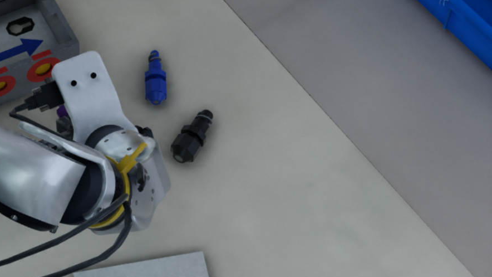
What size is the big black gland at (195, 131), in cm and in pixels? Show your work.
Physical span ≈ 6.4 cm
Edges: (177, 161), (209, 110)
Apparent span = √((209 − 177)² + (161 − 110)²) = 60 px
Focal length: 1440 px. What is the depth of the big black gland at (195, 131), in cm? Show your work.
Depth = focal length × physical span / apparent span = 1440 × 6.4 / 60 = 153.6 cm
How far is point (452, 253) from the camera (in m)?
1.436
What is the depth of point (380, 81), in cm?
152.9
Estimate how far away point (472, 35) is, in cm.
152.9
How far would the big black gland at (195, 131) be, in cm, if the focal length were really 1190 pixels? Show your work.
Depth = focal length × physical span / apparent span = 1190 × 6.4 / 60 = 126.9 cm
